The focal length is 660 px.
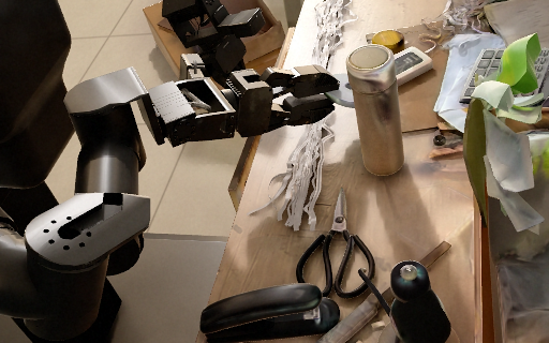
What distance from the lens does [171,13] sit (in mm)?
1147

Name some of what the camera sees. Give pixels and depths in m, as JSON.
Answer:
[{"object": "black stapler", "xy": [230, 324], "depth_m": 0.783}, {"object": "black upright cylinder", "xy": [406, 326], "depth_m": 0.683}, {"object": "steel flask", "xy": [386, 157], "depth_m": 0.931}, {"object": "black handled scissors", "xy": [337, 226], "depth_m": 0.901}]

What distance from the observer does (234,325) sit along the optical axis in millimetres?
785

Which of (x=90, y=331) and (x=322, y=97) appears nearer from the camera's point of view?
(x=322, y=97)

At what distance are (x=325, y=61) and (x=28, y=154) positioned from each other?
1.725ft

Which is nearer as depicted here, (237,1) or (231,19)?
(231,19)

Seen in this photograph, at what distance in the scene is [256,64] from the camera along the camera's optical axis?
2.419 meters

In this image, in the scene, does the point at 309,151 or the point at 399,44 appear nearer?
the point at 309,151

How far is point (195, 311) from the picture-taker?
1.467 meters

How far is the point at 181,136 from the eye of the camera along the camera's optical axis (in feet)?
2.818

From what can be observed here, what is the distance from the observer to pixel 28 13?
35.56 inches

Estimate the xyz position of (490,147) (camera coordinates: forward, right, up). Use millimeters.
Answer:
(709, 233, 26)

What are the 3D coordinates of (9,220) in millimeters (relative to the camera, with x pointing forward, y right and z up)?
(673, -271, -50)

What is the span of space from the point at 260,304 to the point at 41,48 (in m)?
0.488

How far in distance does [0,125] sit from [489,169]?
2.037 ft

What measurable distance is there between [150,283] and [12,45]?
0.804 m

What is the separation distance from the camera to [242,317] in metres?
0.775

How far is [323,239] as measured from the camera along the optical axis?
2.929ft
